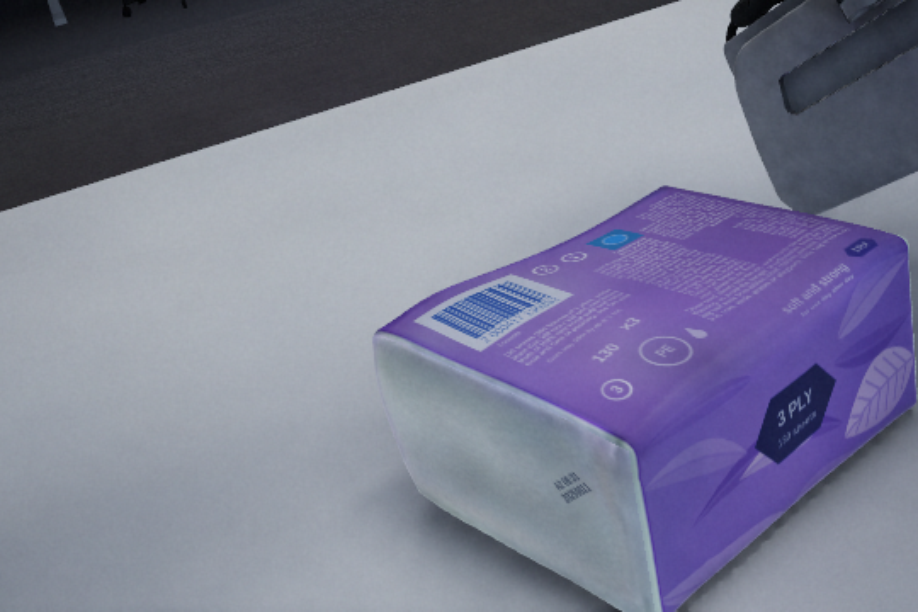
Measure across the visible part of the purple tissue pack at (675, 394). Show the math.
Physical size ≈ 15.6 cm
Edge pixels: (438, 506), (910, 285)
Apparent size = √((910 - 438)² + (506 - 285)²) = 521 px
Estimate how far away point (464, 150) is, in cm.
67.5
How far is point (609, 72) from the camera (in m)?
0.765
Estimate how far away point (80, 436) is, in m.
0.448
